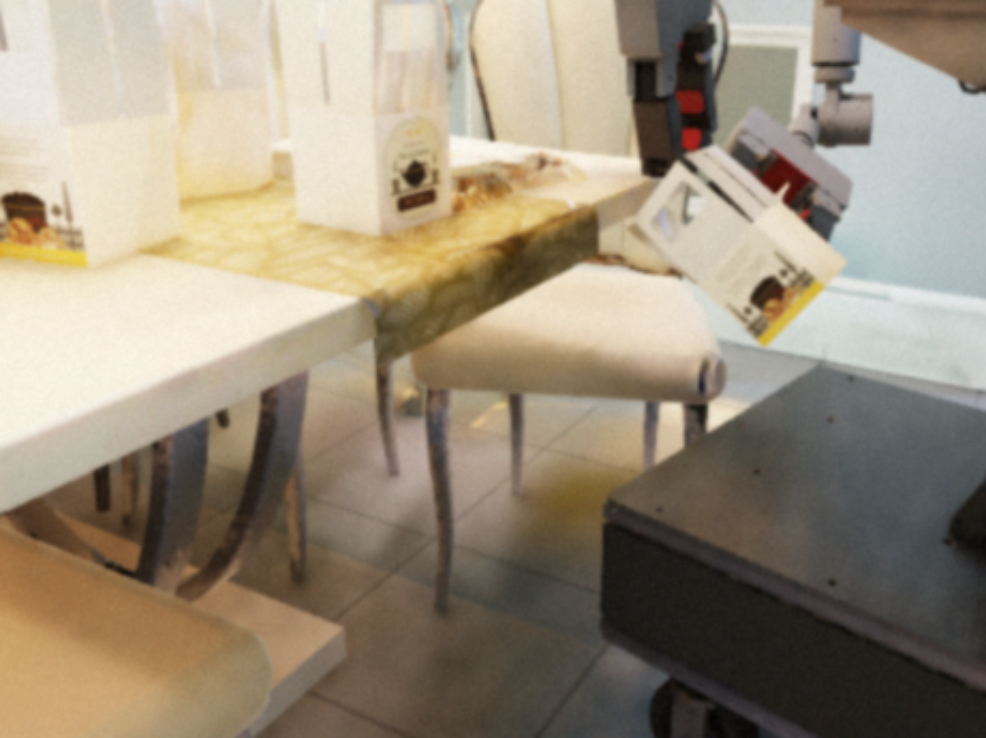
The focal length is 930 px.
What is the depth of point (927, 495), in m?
1.024
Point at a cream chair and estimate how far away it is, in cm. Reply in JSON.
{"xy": [48, 674], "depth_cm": 64.8}
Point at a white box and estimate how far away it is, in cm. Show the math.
Position in the image: (745, 266)
Edges: (667, 173), (814, 299)
Size in pixels = sqrt((814 - 667)^2 + (299 - 173)^2) = 194 px
Actual size: about 20.6 cm
Depth = focal length * actual size / size in pixels = 930 * 20.6 / 194 = 98.8 cm
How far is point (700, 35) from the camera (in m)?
0.969
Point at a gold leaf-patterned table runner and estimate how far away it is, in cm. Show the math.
Position in the image: (493, 266)
Edges: (141, 253), (534, 288)
Size in pixels = sqrt((534 - 141)^2 + (288 - 253)^2) = 395 px
Actual size: about 32.3 cm
Depth = focal length * actual size / size in pixels = 930 * 32.3 / 395 = 76.0 cm
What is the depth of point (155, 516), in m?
1.001
